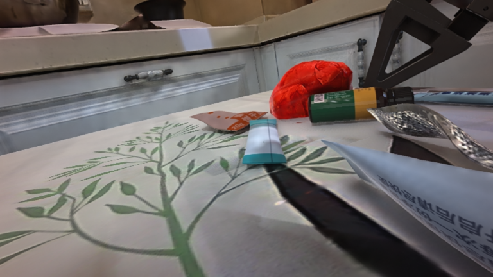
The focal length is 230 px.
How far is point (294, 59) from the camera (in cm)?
78.5
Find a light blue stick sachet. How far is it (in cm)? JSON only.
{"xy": [475, 100], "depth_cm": 16.4}
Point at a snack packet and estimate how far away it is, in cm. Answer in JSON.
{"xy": [233, 119], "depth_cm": 22.3}
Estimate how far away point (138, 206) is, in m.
0.12
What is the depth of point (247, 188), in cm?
11.5
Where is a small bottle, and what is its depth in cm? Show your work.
Position in the image: (334, 107)
Edge pixels: (345, 90), (348, 121)
Size in the image = sqrt((348 - 345)^2 + (121 - 90)^2) = 31 px
Actual size ≈ 2.4 cm
Depth = focal length * actual size / size in the image = 230 * 2.4 / 31 = 17.8 cm
